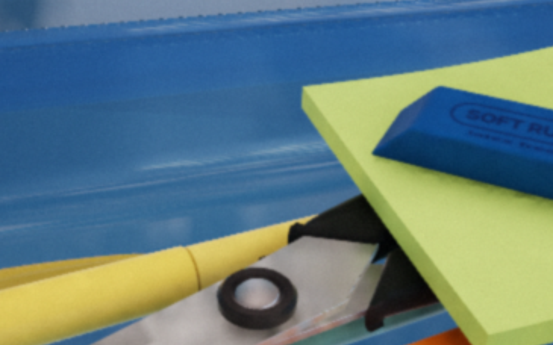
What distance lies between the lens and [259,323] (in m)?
0.122

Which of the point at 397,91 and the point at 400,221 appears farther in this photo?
the point at 397,91

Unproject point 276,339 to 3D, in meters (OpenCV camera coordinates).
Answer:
(0.000, 0.025, 0.122)

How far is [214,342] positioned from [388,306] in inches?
1.14

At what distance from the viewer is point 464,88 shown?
0.173 meters

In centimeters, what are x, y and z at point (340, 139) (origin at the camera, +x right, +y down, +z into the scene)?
(1.2, -0.6, 15.5)

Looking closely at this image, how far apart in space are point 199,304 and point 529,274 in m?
0.051

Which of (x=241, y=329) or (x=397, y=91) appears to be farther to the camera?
(x=397, y=91)

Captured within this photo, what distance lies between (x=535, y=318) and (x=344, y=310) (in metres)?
0.029

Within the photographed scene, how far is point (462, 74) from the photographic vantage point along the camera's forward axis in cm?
17.8

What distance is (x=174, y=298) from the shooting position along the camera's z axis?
14.1cm

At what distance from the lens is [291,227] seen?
143mm

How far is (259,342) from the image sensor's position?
0.120 metres

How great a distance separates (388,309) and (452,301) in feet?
0.040

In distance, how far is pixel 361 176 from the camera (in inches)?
5.83

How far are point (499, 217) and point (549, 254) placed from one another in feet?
0.037

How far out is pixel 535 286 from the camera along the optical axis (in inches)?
4.79

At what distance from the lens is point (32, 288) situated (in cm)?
13.3

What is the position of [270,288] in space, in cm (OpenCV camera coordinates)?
(-0.1, 1.8, 12.7)
